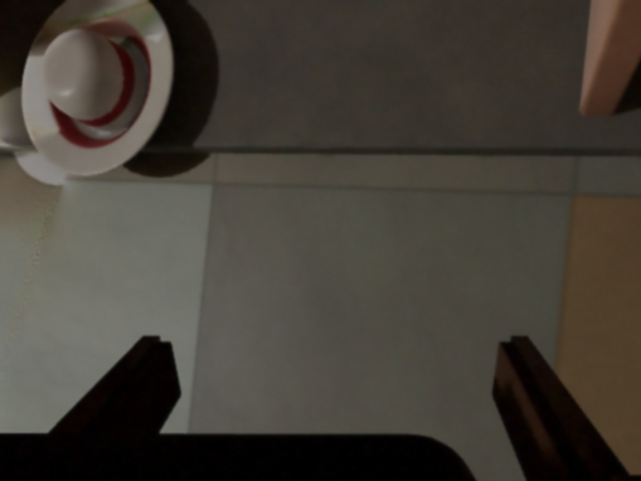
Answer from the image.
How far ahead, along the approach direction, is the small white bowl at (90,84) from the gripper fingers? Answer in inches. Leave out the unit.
13.3
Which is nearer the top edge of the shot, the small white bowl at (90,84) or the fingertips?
the small white bowl at (90,84)
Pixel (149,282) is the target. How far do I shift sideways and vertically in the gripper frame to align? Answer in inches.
left 7.9, down 4.5
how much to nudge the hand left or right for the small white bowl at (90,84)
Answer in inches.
left 8.7
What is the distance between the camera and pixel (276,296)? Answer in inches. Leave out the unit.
16.4
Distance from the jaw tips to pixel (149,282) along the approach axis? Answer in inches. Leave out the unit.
12.9
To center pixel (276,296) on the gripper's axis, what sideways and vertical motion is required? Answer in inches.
left 2.8, down 4.3
